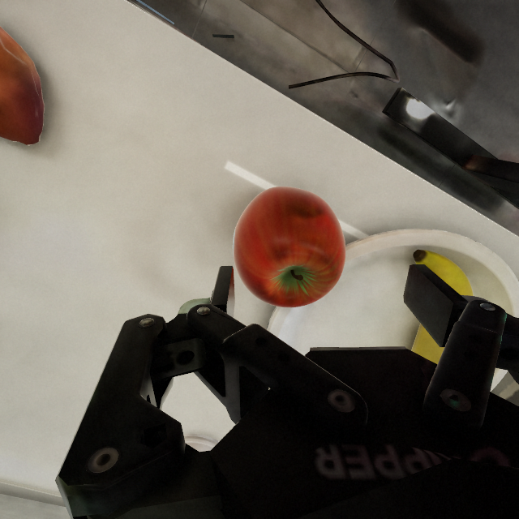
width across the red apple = 6.6 cm
